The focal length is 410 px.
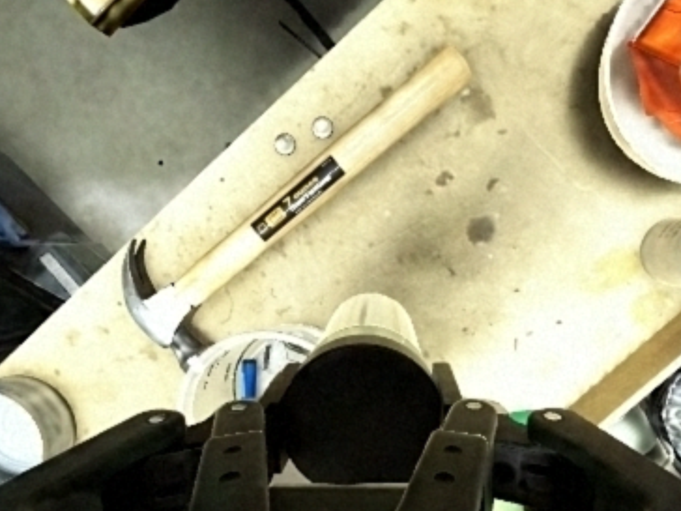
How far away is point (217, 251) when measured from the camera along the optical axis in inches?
11.92

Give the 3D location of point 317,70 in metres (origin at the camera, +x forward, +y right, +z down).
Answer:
(0.306, -0.012, -0.128)

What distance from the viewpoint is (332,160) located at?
0.287 m

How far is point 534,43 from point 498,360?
227mm

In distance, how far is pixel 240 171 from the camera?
0.317 meters

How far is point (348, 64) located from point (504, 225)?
0.159m

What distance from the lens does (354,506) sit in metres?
0.070

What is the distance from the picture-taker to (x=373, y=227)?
0.305 m

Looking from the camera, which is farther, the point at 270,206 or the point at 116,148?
the point at 116,148

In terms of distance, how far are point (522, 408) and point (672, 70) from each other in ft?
0.789

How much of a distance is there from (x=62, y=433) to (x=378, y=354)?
32.2 cm

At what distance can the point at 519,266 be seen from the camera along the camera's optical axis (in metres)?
0.290

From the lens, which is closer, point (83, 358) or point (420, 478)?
point (420, 478)

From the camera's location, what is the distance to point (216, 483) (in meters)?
0.069

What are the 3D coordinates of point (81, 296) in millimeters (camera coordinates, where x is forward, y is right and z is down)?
(340, -191, 34)

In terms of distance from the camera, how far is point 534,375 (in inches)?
11.47

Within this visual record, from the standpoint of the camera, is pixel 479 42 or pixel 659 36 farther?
pixel 479 42

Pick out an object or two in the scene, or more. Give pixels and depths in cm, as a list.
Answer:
- hammer [429,92]: 27.6 cm
